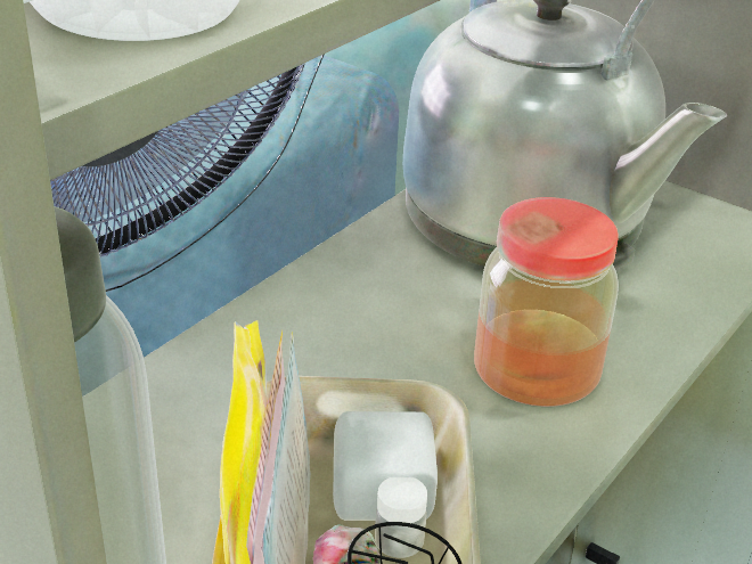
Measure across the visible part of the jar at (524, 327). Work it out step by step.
Actual size ≈ 9.7 cm
Endpoints: (477, 320), (608, 340)
Apparent size = √((608 - 477)² + (340 - 320)²) = 133 px
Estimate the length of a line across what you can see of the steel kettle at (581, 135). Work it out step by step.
Actual size ≈ 25.7 cm
Endpoints: (405, 135), (700, 135)
Apparent size = 700 - 405 = 295 px
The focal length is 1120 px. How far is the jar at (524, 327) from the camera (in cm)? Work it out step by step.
Depth = focal length · actual size / apparent size = 1120 · 9.7 / 133 = 81.7 cm
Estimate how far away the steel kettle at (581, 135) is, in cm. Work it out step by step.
Depth = focal length · actual size / apparent size = 1120 · 25.7 / 295 = 97.6 cm
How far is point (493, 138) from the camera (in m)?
0.91
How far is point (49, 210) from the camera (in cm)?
25.9
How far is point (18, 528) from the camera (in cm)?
31.5
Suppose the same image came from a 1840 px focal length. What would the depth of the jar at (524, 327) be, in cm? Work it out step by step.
Depth = focal length · actual size / apparent size = 1840 · 9.7 / 133 = 134.2 cm
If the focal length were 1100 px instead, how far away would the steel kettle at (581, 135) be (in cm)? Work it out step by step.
Depth = focal length · actual size / apparent size = 1100 · 25.7 / 295 = 95.8 cm
